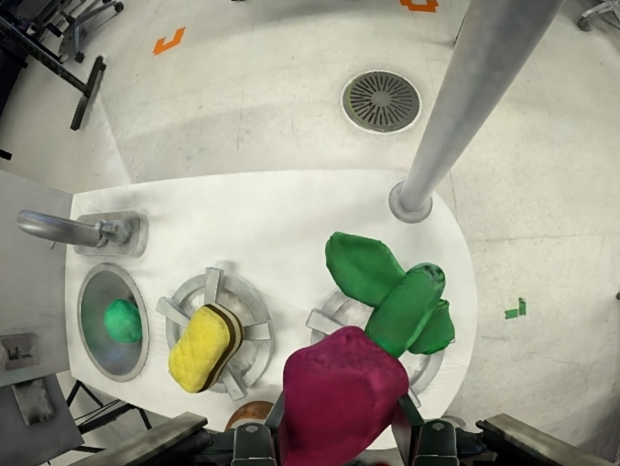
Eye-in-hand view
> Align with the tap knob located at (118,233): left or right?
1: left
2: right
1
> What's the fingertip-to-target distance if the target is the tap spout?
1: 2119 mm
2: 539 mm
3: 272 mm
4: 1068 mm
3
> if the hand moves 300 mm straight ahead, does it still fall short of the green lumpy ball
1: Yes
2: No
2
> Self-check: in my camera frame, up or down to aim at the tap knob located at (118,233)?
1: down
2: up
2
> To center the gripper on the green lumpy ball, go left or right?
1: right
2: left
2
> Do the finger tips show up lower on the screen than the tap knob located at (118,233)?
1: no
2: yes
2
